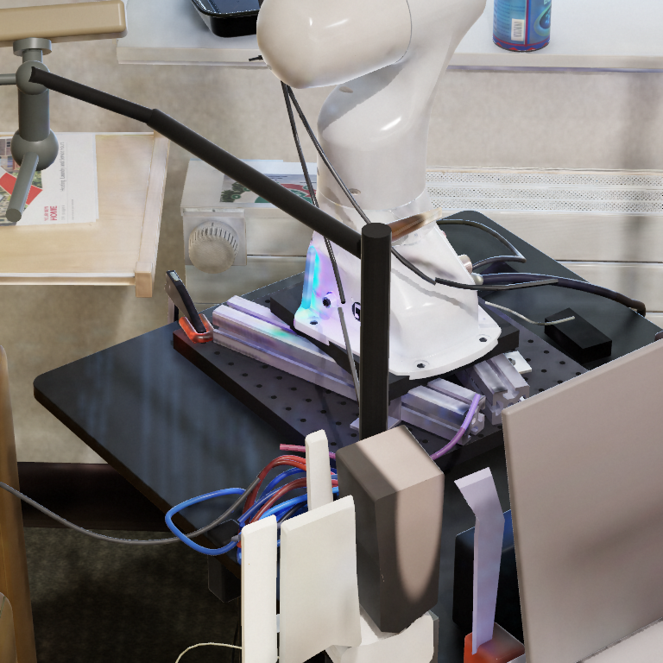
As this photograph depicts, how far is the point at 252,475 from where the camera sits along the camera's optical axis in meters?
2.511

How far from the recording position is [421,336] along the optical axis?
99.39 inches

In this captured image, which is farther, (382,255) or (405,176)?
(405,176)

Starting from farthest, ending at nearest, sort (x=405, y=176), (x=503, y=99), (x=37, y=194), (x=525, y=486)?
(x=503, y=99), (x=37, y=194), (x=405, y=176), (x=525, y=486)

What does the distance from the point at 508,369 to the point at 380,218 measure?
20.3cm

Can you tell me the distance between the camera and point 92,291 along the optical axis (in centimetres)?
344.5

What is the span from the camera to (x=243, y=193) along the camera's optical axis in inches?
127.68

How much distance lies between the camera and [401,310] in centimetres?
251.4

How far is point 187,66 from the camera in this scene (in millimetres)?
3254

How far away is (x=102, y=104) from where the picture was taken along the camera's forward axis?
226.3 centimetres

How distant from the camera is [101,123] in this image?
3.306 m

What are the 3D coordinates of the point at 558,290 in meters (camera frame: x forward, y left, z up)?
(2.799, -0.250, 0.045)

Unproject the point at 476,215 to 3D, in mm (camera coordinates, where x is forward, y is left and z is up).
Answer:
(2935, -168, 134)

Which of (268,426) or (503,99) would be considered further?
(503,99)

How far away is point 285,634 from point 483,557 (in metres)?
0.200

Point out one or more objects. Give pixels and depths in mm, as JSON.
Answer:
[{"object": "knob", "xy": [210, 256], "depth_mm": 3203}, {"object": "bent flat strip", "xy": [489, 539], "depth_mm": 2128}, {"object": "open wooden drawer", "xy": [88, 248], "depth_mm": 2960}]

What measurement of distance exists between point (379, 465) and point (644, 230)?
1.215m

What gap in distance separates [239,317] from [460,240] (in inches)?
14.11
